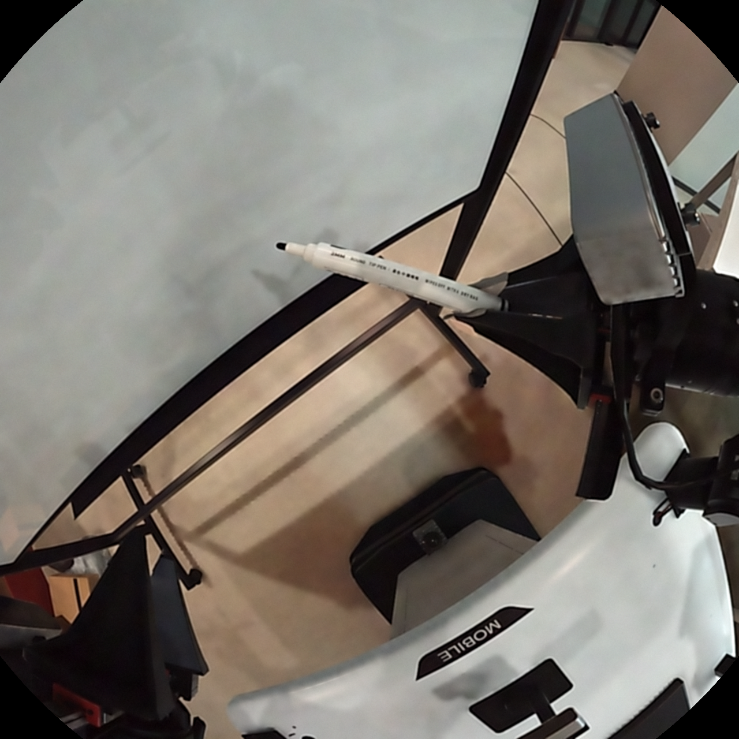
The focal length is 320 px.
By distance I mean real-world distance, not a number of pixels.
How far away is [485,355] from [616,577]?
33.76 inches

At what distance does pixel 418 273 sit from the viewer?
0.162 meters

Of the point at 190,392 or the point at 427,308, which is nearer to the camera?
the point at 190,392

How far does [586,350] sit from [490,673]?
1.144 ft

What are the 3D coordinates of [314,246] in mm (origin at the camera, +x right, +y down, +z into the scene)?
(-31, -68, 168)

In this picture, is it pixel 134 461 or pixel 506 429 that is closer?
pixel 134 461

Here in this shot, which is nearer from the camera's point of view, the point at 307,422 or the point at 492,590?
the point at 492,590

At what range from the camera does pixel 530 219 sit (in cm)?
114.8

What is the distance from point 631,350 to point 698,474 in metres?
0.284

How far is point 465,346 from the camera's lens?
94.5cm

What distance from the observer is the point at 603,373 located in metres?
0.110

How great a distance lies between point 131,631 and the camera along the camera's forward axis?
0.248 feet

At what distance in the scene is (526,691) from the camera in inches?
7.47

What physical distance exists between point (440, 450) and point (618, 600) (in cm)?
75.5

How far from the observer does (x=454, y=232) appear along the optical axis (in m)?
0.574

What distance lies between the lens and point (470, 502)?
0.814m

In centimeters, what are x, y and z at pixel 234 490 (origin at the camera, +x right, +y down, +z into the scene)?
(-45.4, 40.8, 96.9)
